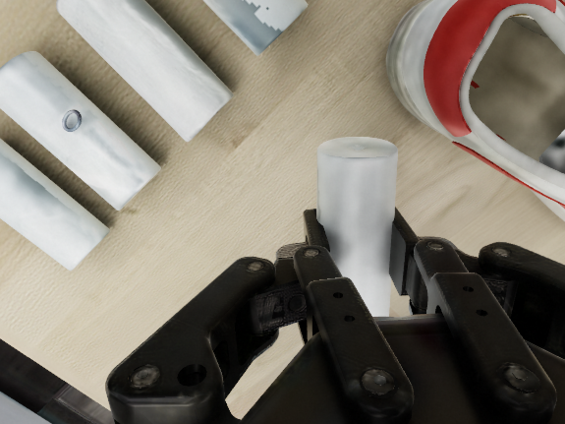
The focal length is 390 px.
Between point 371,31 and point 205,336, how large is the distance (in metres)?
0.169

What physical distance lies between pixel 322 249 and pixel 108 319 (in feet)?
0.634

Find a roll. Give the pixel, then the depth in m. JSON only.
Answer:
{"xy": [108, 31], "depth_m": 0.166}

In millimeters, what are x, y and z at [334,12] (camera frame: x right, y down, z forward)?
(26, -98, 191)

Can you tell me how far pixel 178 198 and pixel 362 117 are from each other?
11.3 cm

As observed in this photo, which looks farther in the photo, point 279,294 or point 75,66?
point 75,66

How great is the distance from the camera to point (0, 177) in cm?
19.3

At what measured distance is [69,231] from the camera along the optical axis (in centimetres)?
20.5

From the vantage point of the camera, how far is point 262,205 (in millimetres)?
229

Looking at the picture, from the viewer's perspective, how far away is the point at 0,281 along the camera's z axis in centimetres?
24.8

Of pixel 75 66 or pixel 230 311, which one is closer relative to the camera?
pixel 230 311

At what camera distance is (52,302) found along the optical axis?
0.254 m

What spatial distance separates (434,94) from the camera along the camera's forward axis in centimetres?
14.6

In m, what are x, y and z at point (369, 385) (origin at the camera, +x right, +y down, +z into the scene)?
(0.016, 0.031, 0.070)

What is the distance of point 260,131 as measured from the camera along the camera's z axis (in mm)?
213

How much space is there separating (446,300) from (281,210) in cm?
14.3

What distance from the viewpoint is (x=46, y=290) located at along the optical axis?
250mm

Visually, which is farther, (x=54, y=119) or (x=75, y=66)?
(x=75, y=66)
